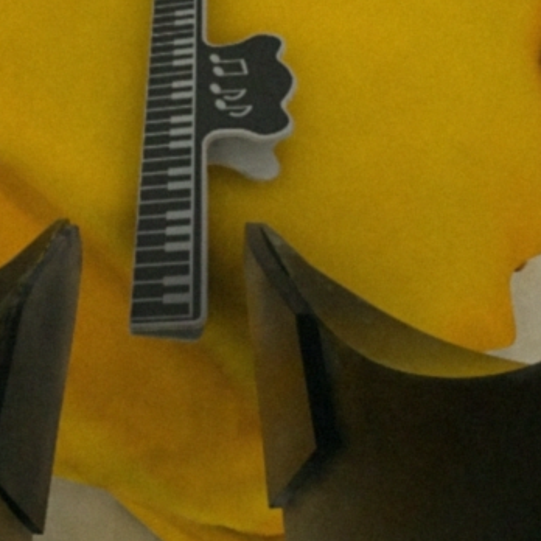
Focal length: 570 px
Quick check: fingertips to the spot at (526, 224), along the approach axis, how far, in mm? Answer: 17 mm
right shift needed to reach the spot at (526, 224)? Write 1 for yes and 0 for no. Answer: 1
